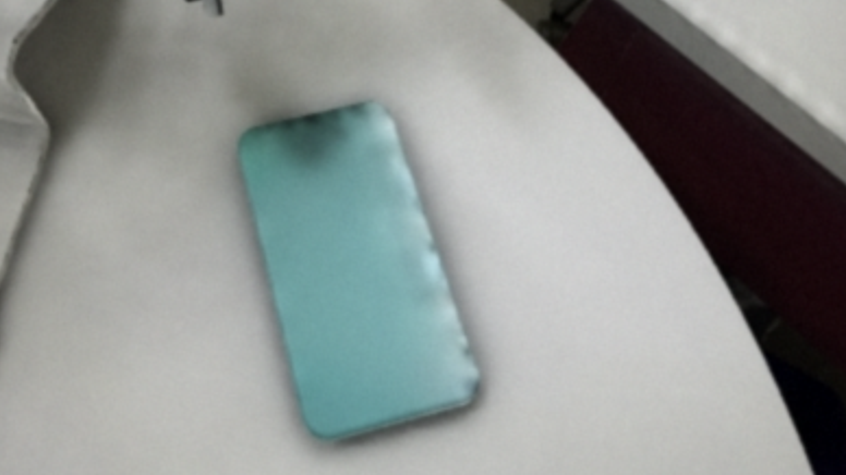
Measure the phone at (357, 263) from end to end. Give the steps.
Physical span ≈ 13.7 cm
Endpoints: (319, 111), (397, 422)
Span in pixels = √((397 - 319)² + (422 - 111)²) = 321 px
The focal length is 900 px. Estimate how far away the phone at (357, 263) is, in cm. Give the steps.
Distance from the camera = focal length × physical span / span in pixels = 900 × 13.7 / 321 = 38.4 cm
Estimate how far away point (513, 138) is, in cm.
41.5
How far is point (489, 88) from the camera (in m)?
0.428
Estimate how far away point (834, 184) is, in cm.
44.8
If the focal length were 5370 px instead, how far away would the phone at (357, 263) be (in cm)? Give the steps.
Distance from the camera = focal length × physical span / span in pixels = 5370 × 13.7 / 321 = 229.2 cm
